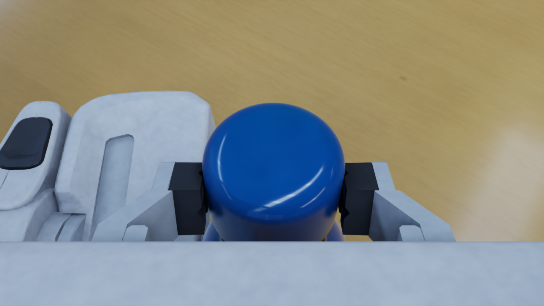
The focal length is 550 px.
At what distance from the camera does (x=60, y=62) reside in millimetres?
506

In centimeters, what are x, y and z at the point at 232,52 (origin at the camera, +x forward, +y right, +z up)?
(50.9, -3.7, 9.3)

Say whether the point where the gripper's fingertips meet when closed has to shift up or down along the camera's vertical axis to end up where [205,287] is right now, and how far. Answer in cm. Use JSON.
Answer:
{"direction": "down", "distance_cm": 2.1}

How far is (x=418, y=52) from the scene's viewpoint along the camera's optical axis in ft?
1.66

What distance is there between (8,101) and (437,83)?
38.3 centimetres

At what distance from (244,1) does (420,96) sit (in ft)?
0.63

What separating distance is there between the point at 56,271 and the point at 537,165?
0.43 m

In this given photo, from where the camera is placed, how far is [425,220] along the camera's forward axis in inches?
5.83

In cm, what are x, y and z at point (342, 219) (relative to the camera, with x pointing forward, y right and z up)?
(17.2, 2.2, -2.1)

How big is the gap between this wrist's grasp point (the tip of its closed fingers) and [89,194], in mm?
137

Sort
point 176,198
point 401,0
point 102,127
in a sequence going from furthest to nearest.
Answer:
point 401,0
point 102,127
point 176,198

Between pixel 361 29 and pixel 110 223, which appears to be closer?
pixel 110 223

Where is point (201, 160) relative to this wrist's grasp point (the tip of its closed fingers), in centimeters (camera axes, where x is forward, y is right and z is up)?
(10.9, -3.8, 0.4)

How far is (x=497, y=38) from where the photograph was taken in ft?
1.68

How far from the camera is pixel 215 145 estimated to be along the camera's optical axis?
16.2cm

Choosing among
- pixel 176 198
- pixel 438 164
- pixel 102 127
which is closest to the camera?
pixel 176 198

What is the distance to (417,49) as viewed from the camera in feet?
1.67

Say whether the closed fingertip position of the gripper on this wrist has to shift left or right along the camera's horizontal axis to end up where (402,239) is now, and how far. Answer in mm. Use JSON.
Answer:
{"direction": "right", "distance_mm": 33}

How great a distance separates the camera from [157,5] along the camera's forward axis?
1.747 feet

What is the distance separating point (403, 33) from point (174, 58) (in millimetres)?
216

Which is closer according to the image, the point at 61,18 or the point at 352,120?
the point at 352,120

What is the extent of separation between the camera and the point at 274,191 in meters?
0.15

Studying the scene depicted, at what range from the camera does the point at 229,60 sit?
1.657 ft

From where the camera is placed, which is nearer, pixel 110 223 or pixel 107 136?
pixel 110 223

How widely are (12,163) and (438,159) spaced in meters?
0.33

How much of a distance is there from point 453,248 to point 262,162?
0.186 feet

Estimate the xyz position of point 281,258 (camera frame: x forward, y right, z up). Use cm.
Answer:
(12.5, 0.2, -2.4)
